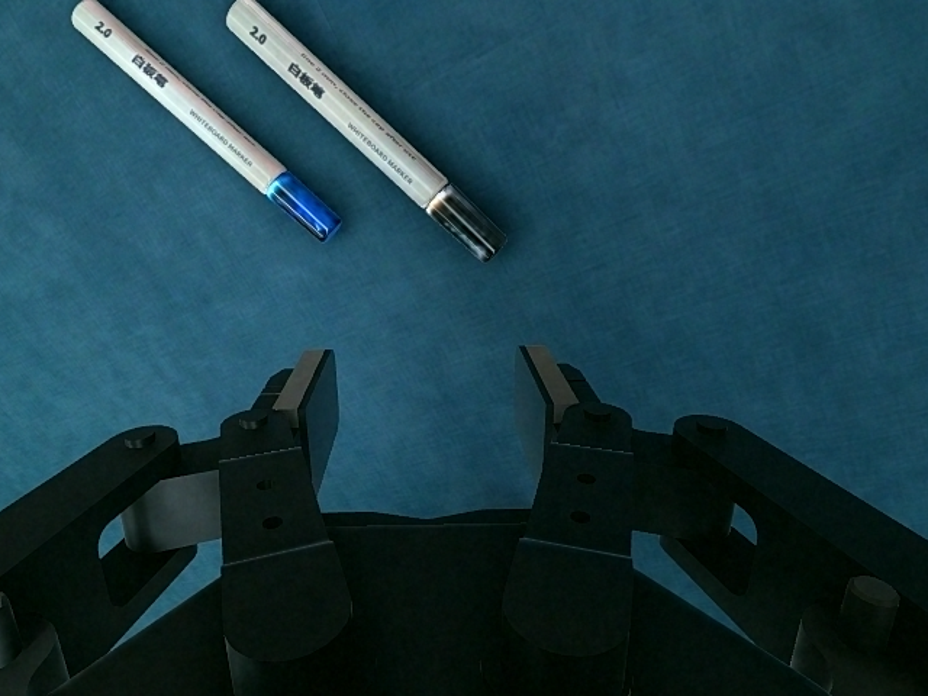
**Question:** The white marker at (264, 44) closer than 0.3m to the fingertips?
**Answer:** Yes

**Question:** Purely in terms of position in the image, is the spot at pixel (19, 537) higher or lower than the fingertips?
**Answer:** In the image, the spot at pixel (19, 537) appears lower than the fingertips.

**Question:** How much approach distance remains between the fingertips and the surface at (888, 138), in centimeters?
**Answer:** 8.1cm or so.

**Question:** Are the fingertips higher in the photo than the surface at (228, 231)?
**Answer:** No.

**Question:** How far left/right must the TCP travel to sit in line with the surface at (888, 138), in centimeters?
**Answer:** Maybe 15.8cm to the right.

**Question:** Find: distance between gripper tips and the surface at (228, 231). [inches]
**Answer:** approx 7.5in

